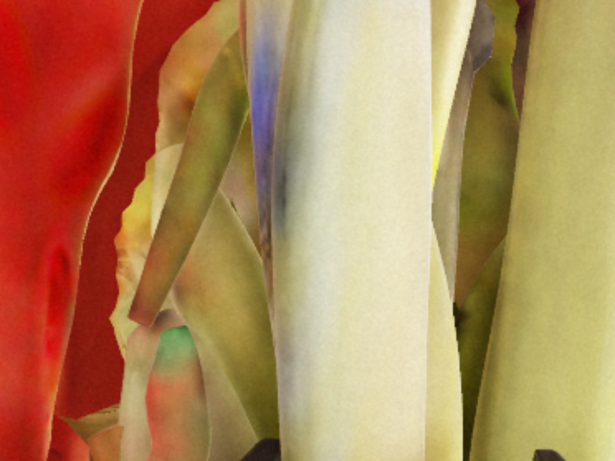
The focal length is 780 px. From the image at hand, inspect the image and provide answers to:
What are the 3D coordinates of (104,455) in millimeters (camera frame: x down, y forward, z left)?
(39, 137, 34)

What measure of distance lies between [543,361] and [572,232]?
2.1 centimetres

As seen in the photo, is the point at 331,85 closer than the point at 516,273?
Yes

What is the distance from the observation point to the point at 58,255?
12.4 centimetres

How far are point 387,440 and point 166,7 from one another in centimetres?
14.7

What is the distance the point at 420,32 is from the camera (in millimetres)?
92

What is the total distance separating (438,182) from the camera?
138mm

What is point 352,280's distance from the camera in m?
0.093

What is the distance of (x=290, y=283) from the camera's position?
9.4 centimetres

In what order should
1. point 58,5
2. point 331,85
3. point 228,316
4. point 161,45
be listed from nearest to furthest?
1. point 331,85
2. point 58,5
3. point 228,316
4. point 161,45

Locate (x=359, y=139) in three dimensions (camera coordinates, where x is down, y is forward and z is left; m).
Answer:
(-0.010, 0.091, -0.006)

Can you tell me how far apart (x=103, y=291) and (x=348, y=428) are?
0.163m

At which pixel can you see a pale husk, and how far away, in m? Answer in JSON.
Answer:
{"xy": [382, 222], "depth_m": 0.093}

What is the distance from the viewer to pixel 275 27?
4.40 inches

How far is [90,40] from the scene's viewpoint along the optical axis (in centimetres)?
12.0

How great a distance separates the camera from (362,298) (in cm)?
9.3

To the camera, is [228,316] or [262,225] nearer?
[262,225]

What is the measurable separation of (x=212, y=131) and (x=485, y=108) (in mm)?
51
